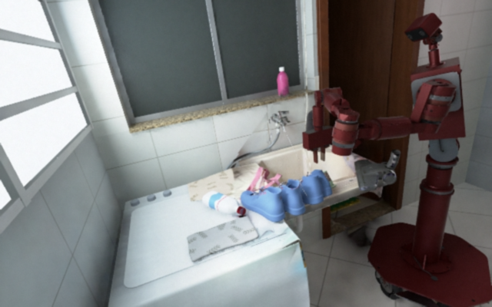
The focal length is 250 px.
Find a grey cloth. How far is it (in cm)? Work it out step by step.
Location: (226, 239)
Opposite edges: (188, 249), (254, 225)
Apparent span = sqrt((254 - 188)**2 + (249 - 225)**2) = 70 px
Real span ~ 25.3 cm
Depth = focal length * real span / apparent span = 250 * 25.3 / 70 = 90.4 cm
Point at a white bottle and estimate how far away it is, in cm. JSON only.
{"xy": [215, 197], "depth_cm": 111.6}
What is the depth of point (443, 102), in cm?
82.9
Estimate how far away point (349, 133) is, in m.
0.789
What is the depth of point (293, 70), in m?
1.658
